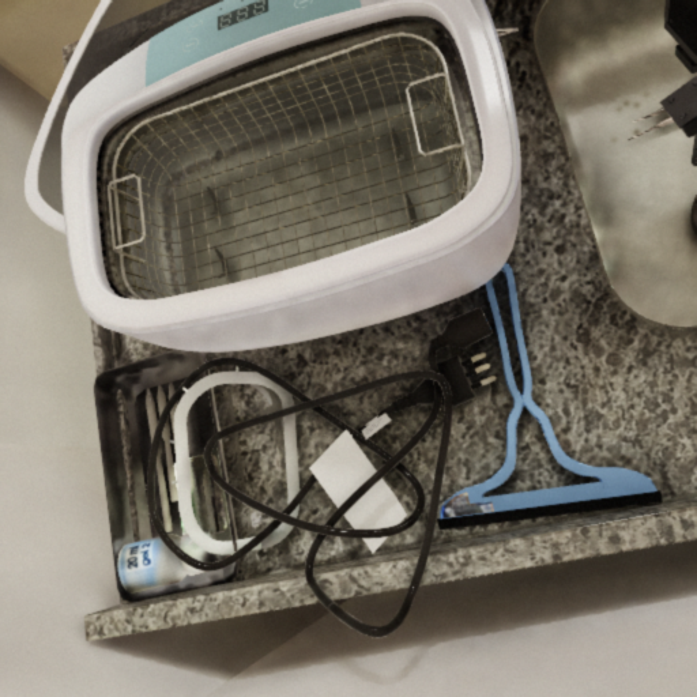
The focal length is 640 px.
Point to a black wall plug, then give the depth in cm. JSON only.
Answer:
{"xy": [464, 388], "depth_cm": 46.7}

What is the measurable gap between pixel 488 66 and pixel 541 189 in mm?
164

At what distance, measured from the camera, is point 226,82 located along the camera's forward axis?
42.5 cm

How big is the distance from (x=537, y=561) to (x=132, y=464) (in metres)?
0.33

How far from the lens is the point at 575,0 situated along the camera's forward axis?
1.797ft

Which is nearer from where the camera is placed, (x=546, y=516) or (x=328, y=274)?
(x=328, y=274)

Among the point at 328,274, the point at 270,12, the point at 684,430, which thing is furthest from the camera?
the point at 684,430

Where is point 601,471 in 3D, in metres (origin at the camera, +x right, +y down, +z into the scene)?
(0.171, 0.083, 0.436)

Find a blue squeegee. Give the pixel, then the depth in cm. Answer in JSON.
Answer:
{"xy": [468, 512], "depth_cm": 46.0}

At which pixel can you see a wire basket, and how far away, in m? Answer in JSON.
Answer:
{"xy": [455, 115], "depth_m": 0.368}

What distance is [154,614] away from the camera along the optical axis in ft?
1.53

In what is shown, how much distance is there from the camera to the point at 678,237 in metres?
0.58

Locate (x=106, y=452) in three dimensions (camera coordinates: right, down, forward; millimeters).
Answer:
(-199, 86, 530)

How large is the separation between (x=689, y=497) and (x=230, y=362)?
1.126 feet

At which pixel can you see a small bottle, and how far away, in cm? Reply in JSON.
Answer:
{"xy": [154, 572], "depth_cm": 47.9}

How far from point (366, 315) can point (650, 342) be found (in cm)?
20.6

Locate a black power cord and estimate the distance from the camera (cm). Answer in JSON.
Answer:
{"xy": [321, 596], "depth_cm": 40.8}

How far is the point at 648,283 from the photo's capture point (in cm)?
57.6

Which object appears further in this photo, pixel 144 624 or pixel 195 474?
pixel 195 474

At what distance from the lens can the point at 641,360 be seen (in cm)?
45.5

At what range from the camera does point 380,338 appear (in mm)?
513

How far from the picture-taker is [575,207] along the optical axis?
48.7 cm
